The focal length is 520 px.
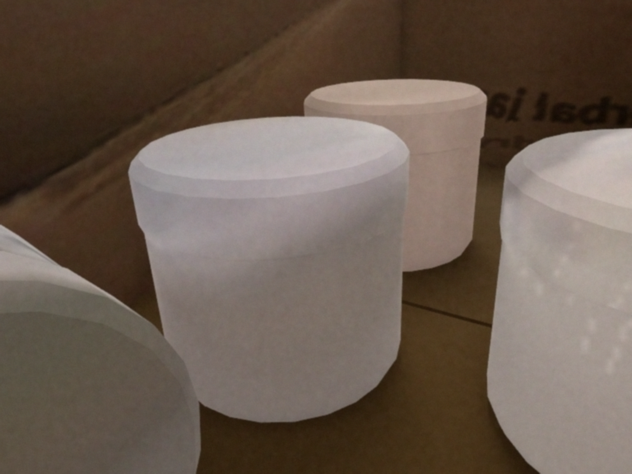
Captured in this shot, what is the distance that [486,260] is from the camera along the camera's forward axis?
0.213m

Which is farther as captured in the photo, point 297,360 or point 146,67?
point 146,67

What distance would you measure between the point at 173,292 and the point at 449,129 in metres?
0.113

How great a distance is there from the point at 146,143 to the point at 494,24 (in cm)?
22.0

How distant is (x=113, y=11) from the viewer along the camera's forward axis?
6.51 inches

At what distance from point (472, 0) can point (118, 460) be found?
309 mm

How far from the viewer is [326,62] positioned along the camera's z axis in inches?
10.61

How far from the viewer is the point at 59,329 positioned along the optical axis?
65 mm

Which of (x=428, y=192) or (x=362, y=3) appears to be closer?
(x=428, y=192)

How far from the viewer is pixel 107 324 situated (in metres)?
0.070

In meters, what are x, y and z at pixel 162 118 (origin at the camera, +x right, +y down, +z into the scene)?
(-0.056, -0.044, 0.190)

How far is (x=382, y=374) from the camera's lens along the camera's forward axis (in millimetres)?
142

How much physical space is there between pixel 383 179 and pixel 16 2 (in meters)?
0.113

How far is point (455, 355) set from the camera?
157 mm

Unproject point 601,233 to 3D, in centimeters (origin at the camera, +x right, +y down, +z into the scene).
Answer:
(4.8, -0.1, 8.6)

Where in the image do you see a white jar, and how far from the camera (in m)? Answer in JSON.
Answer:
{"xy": [221, 332], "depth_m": 0.123}

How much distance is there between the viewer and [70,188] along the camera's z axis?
0.165 metres
